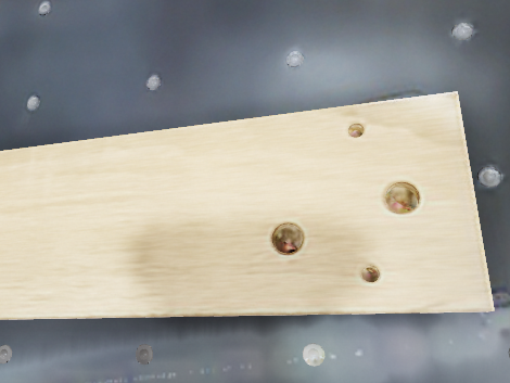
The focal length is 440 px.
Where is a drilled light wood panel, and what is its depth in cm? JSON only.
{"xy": [324, 208], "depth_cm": 18.7}
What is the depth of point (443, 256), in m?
0.170
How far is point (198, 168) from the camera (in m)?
0.208
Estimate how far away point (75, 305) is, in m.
0.206
